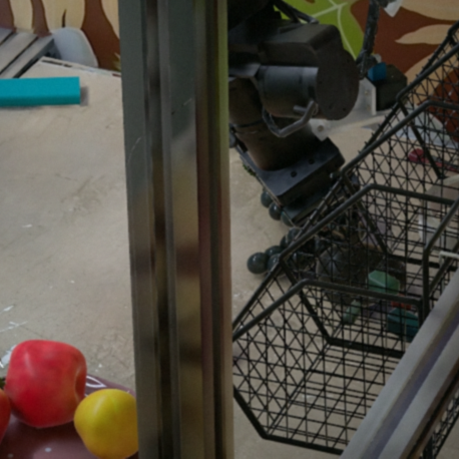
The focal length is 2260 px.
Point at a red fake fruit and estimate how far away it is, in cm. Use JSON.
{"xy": [51, 377], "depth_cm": 179.1}
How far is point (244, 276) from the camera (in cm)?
202.7
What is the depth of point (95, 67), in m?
2.404
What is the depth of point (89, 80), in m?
2.333
